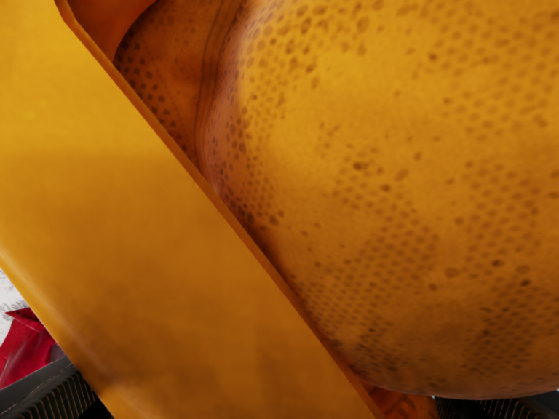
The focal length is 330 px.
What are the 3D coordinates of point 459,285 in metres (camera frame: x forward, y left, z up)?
(0.042, -0.023, -0.010)

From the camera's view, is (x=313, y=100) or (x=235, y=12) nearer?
(x=313, y=100)

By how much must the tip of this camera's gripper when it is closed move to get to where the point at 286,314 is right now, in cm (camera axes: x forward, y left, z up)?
(-4.0, 0.0, 2.4)

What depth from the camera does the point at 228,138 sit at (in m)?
0.061

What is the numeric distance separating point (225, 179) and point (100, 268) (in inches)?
1.04

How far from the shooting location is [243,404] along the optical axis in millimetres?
61

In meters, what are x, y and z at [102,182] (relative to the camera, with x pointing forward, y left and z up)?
(0.050, 0.027, 0.004)

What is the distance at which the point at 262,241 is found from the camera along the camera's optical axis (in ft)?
0.183

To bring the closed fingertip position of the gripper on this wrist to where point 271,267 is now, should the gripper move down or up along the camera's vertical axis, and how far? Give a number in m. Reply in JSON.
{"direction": "up", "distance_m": 0.032}

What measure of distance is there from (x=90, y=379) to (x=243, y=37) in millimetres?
76

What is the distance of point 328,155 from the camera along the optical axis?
0.144ft

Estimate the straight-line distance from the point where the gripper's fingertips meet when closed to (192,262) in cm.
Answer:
5.5

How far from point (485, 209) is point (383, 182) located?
1.2 centimetres

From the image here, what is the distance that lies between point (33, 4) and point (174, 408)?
7.2 centimetres

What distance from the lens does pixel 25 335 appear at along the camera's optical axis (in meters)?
0.389

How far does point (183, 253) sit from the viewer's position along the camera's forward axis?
2.08 inches

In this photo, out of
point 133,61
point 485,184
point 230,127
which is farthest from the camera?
point 133,61

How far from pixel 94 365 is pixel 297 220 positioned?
0.053 metres

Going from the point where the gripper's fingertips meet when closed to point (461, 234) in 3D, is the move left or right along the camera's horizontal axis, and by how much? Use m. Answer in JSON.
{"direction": "right", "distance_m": 0.020}

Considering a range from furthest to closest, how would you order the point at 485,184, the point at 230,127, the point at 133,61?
the point at 133,61
the point at 230,127
the point at 485,184

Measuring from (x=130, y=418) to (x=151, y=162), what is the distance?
5.8 centimetres

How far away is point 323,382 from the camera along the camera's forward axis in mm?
58

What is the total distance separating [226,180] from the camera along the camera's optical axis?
6.3 centimetres

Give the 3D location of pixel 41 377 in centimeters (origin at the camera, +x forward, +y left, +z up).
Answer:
(6.5, 4.7, -3.3)

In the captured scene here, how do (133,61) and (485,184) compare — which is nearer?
(485,184)

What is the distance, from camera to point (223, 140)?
6.3 cm

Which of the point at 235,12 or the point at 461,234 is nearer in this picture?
the point at 461,234
